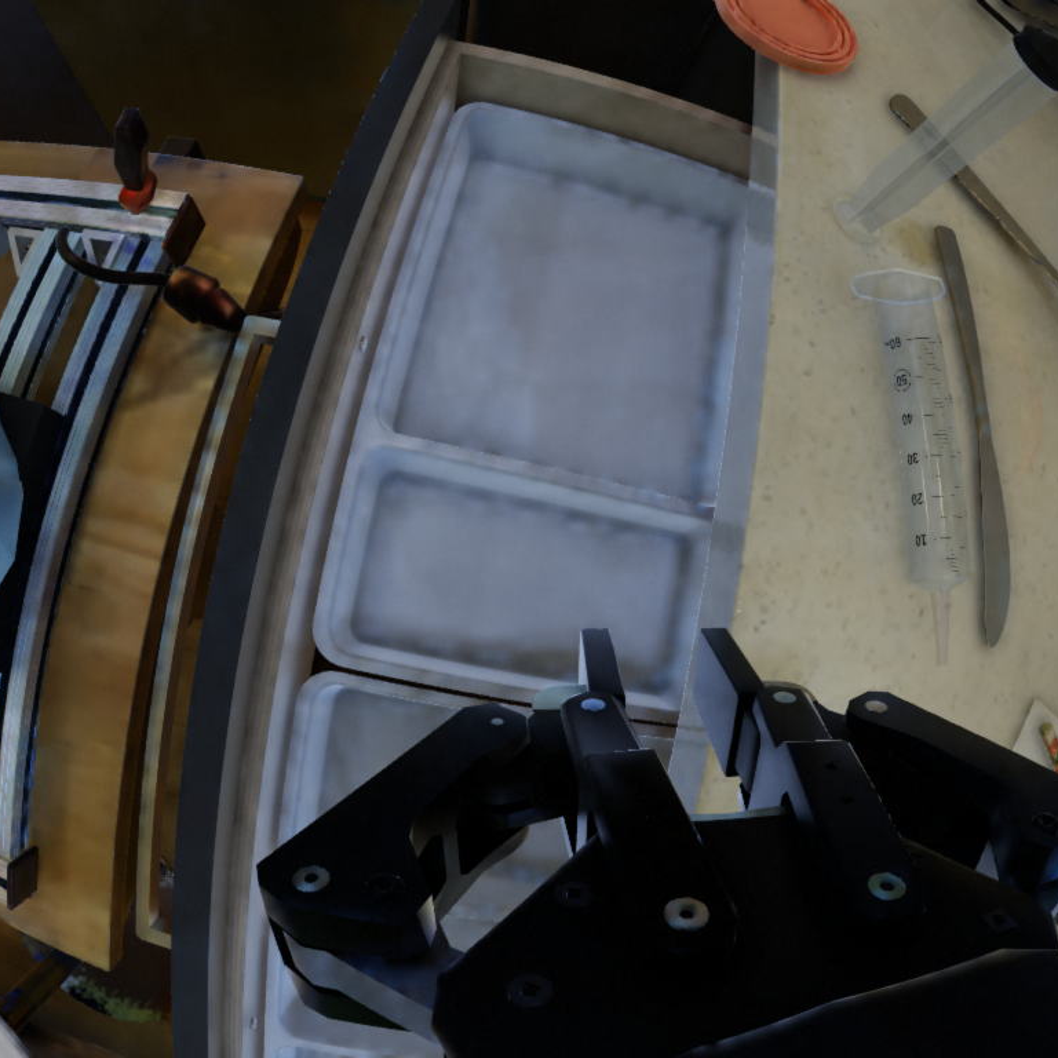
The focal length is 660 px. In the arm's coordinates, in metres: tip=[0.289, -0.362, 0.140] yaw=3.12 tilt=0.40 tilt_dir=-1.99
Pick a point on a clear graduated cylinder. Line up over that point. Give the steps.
Clear graduated cylinder: at (937, 553)
Spot straight below the gripper: (524, 628)
Error right in the image ≈ 0.145 m
Error up in the image ≈ 0.035 m
Image right, in the arm's axes = (cos(yaw), sin(yaw)) = (cos(3.12), sin(3.12)) = (-1.000, 0.022)
Image up, in the arm's axes = (-sin(yaw), cos(yaw)) = (-0.022, -1.000)
Move = error right * image right + error up * image up = 0.145 * (-1.000, 0.022) + 0.035 * (-0.022, -1.000) = (-0.146, -0.032) m
Goal = tip + move = (0.289, -0.362) + (-0.146, -0.032) = (0.143, -0.394) m
Length of the move = sqrt((-0.146)^2 + (-0.032)^2) = 0.149 m
Lined up to begin with (within 0.02 m)? 0.149 >= 0.02, so no
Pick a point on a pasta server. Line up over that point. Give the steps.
Pasta server: at (999, 214)
Spot straight below the gripper: (524, 628)
Error right in the image ≈ 0.255 m
Error up in the image ≈ 0.241 m
Image right, in the arm's axes = (cos(yaw), sin(yaw)) = (cos(3.12), sin(3.12)) = (-1.000, 0.022)
Image up, in the arm's axes = (-sin(yaw), cos(yaw)) = (-0.022, -1.000)
Move = error right * image right + error up * image up = 0.255 * (-1.000, 0.022) + 0.241 * (-0.022, -1.000) = (-0.260, -0.235) m
Goal = tip + move = (0.289, -0.362) + (-0.260, -0.235) = (0.029, -0.597) m
Length of the move = sqrt((-0.260)^2 + (-0.235)^2) = 0.350 m
Lined up to begin with (within 0.02 m)? 0.350 >= 0.02, so no
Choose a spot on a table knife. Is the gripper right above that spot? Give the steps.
Table knife: at (992, 547)
Spot straight below the gripper: (524, 628)
Error right in the image ≈ 0.206 m
Error up in the image ≈ 0.040 m
Image right, in the arm's axes = (cos(yaw), sin(yaw)) = (cos(3.12), sin(3.12)) = (-1.000, 0.022)
Image up, in the arm's axes = (-sin(yaw), cos(yaw)) = (-0.022, -1.000)
Move = error right * image right + error up * image up = 0.206 * (-1.000, 0.022) + 0.040 * (-0.022, -1.000) = (-0.207, -0.035) m
Goal = tip + move = (0.289, -0.362) + (-0.207, -0.035) = (0.082, -0.397) m
Length of the move = sqrt((-0.207)^2 + (-0.035)^2) = 0.210 m
Lined up (within 0.02 m)? 0.210 >= 0.02, so no
